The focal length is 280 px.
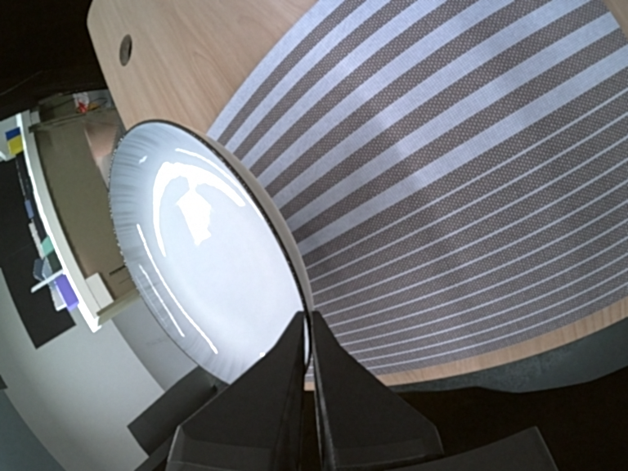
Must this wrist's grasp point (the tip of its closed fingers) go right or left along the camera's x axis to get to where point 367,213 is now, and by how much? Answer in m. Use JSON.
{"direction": "right", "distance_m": 0.041}

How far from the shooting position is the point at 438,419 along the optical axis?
94.3 centimetres

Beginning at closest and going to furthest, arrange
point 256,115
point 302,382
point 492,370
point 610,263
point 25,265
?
point 302,382 < point 610,263 < point 256,115 < point 492,370 < point 25,265

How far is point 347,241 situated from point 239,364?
0.12m

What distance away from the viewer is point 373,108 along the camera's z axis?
0.540ft

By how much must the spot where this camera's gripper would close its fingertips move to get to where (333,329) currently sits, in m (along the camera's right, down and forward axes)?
(0.022, 0.057, 0.151)

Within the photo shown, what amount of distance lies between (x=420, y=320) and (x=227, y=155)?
19.4 cm

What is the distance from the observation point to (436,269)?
0.613 feet

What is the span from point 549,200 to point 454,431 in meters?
1.15

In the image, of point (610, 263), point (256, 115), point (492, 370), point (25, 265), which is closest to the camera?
point (610, 263)

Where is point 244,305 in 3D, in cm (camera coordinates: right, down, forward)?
(-4.3, 4.3, 16.3)

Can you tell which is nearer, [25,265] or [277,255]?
[277,255]

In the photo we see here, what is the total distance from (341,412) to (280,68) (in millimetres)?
213

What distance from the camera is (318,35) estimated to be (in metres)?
0.16

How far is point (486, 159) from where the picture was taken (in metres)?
0.14

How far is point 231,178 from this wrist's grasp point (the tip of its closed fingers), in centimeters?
7.4

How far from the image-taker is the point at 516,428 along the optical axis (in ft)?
2.29

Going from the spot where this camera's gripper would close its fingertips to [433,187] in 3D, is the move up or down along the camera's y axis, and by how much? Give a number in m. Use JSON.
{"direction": "up", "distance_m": 0.067}

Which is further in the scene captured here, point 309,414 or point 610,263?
point 309,414

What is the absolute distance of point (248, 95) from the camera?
0.20 meters

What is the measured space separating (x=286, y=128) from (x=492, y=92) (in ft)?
0.49

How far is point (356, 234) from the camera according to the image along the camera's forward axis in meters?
0.21

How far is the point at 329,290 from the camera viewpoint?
0.25 metres

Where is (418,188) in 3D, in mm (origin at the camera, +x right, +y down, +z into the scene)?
(69, -31, 172)

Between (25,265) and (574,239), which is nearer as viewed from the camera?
(574,239)

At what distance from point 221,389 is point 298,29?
4.856 feet

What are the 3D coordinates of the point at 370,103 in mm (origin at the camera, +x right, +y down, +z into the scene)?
(37, -86, 164)
